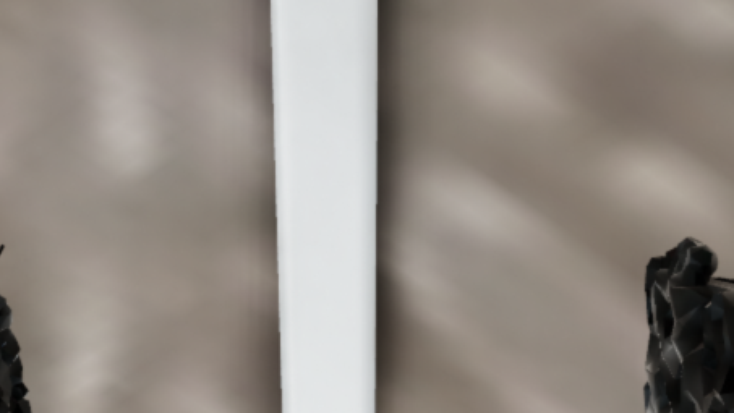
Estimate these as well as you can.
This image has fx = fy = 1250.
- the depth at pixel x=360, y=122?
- Roughly 12.1 centimeters
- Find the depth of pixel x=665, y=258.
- Roughly 8.2 centimeters
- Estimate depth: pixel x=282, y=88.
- Roughly 12.0 centimeters
